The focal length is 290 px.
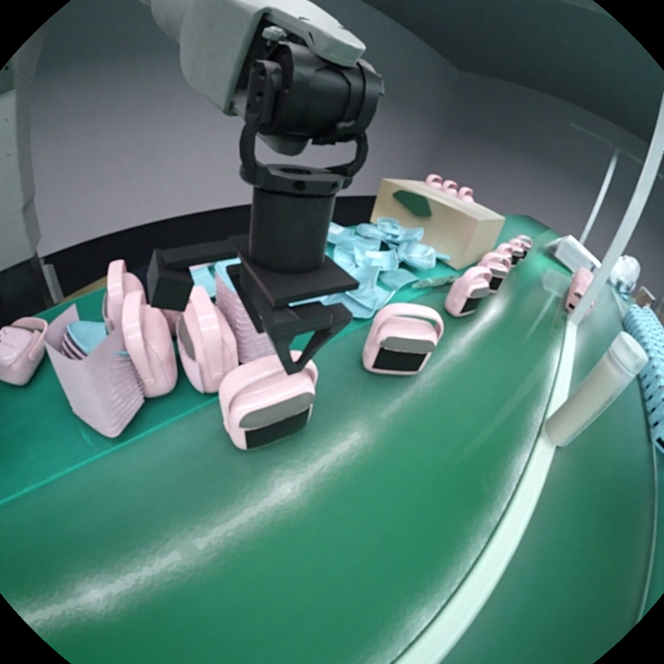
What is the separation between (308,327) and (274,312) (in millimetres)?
27

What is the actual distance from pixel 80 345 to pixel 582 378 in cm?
100.7

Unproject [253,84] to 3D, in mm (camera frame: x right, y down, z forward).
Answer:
(-44, -137, 116)

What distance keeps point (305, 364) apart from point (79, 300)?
1.807ft

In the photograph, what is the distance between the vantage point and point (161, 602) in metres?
0.162

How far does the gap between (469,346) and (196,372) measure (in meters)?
0.515

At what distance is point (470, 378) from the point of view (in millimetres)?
494

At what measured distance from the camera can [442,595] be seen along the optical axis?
21.2cm

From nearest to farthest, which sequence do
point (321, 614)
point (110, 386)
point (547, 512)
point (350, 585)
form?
point (321, 614), point (350, 585), point (110, 386), point (547, 512)

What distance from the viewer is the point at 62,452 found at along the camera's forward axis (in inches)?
9.32

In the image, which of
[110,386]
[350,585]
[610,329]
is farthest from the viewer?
[610,329]

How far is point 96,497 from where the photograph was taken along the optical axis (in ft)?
0.725

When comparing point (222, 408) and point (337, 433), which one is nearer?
point (222, 408)

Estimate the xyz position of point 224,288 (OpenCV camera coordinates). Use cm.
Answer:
(-14.5, -5.9, 37.4)

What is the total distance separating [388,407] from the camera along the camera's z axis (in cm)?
41.6

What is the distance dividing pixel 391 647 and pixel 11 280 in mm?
954

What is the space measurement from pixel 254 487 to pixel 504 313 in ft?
2.483

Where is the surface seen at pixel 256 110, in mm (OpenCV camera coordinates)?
(-42, -121, 123)

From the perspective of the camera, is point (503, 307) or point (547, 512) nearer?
point (547, 512)

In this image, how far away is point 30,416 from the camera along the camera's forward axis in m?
0.248

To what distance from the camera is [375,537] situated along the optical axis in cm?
26.6

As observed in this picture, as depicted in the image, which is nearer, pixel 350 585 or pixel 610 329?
pixel 350 585

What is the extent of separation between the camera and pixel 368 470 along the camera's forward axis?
1.091ft
